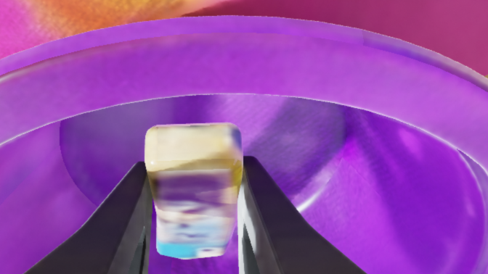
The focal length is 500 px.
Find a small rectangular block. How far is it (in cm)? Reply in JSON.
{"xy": [195, 210], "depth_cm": 12.3}
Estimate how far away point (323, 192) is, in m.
0.178
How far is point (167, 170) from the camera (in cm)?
9.8
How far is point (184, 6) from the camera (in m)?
0.135
